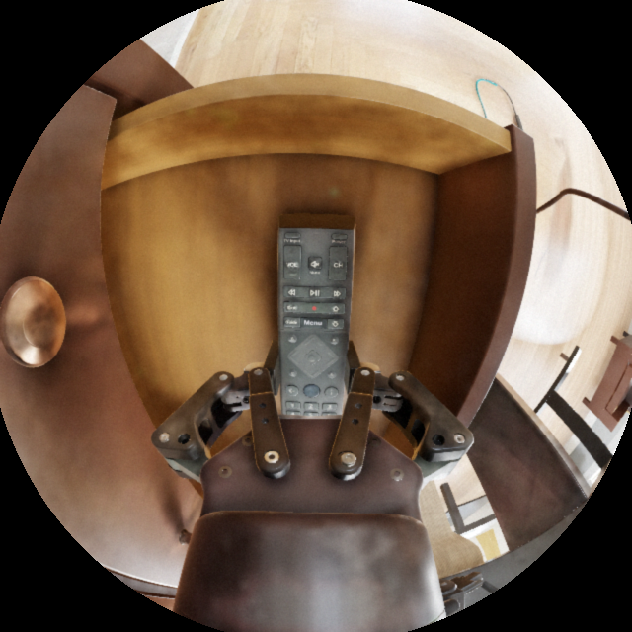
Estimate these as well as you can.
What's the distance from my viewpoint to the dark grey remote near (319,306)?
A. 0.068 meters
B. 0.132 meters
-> B
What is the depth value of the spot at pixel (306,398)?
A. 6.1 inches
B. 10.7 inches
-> A
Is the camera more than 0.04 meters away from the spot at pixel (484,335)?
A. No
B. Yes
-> B
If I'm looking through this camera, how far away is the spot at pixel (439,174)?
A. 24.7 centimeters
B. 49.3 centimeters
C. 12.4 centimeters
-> C
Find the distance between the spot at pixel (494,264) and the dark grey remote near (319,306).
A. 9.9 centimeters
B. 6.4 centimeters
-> A
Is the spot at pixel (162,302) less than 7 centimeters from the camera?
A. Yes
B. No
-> B
